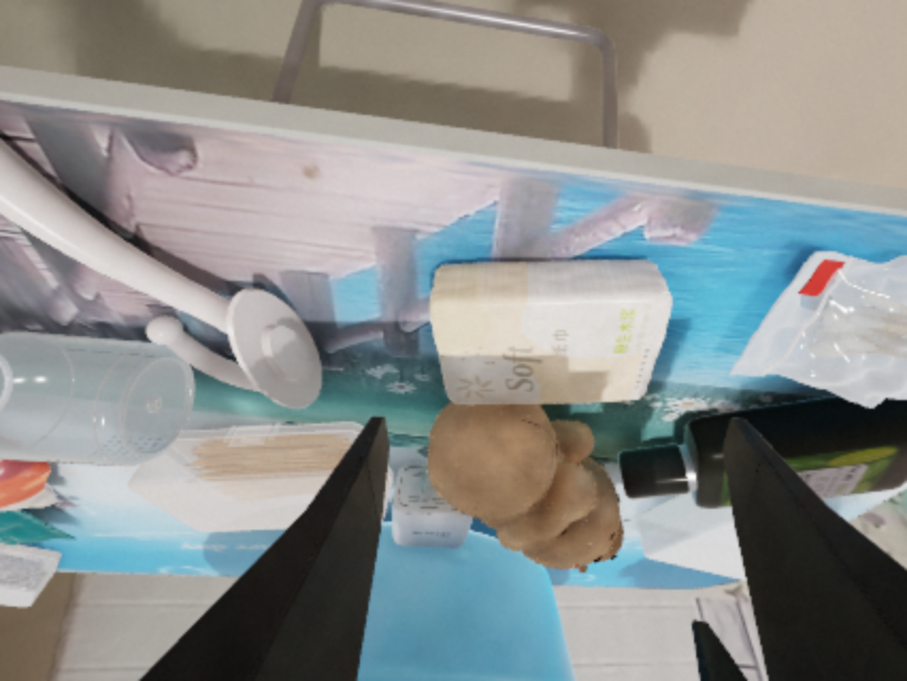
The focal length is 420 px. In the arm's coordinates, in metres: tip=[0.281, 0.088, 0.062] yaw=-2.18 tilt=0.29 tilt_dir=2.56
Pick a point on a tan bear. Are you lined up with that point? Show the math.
Tan bear: at (580, 516)
Going straight down, the gripper lands at: (550, 378)
Error right in the picture: about 0.012 m
Error up in the picture: about -0.056 m
Picture right, in the arm's axes = (cos(yaw), sin(yaw)) = (cos(-2.18), sin(-2.18)) = (-0.572, -0.820)
Picture up, in the arm's axes = (-sin(yaw), cos(yaw)) = (0.820, -0.572)
Move = error right * picture right + error up * picture up = 0.012 * (-0.572, -0.820) + (-0.056) * (0.820, -0.572) = (-0.053, 0.022) m
Goal = tip + move = (0.281, 0.088) + (-0.053, 0.022) = (0.228, 0.110) m
Length of the move = sqrt((-0.053)^2 + 0.022^2) = 0.057 m
Lined up (within 0.02 m)? 0.057 >= 0.02, so no
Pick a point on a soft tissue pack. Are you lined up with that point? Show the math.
Soft tissue pack: at (614, 326)
Going straight down, the gripper lands at: (550, 378)
Error right in the picture: about 0.016 m
Error up in the picture: about 0.023 m
Picture right, in the arm's axes = (cos(yaw), sin(yaw)) = (cos(-2.18), sin(-2.18)) = (-0.572, -0.820)
Picture up, in the arm's axes = (-sin(yaw), cos(yaw)) = (0.820, -0.572)
Move = error right * picture right + error up * picture up = 0.016 * (-0.572, -0.820) + 0.023 * (0.820, -0.572) = (0.010, -0.026) m
Goal = tip + move = (0.281, 0.088) + (0.010, -0.026) = (0.291, 0.062) m
Length of the move = sqrt(0.010^2 + (-0.026)^2) = 0.028 m
Lined up (within 0.02 m)? 0.028 >= 0.02, so no
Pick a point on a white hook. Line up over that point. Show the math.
White hook: at (294, 369)
Going straight down, the gripper lands at: (550, 378)
Error right in the picture: about -0.082 m
Error up in the picture: about 0.000 m
Picture right, in the arm's axes = (cos(yaw), sin(yaw)) = (cos(-2.18), sin(-2.18)) = (-0.572, -0.820)
Picture up, in the arm's axes = (-sin(yaw), cos(yaw)) = (0.820, -0.572)
Move = error right * picture right + error up * picture up = -0.082 * (-0.572, -0.820) + 0.000 * (0.820, -0.572) = (0.047, 0.067) m
Goal = tip + move = (0.281, 0.088) + (0.047, 0.067) = (0.328, 0.155) m
Length of the move = sqrt(0.047^2 + 0.067^2) = 0.082 m
Already lined up (within 0.02 m)? 0.082 >= 0.02, so no
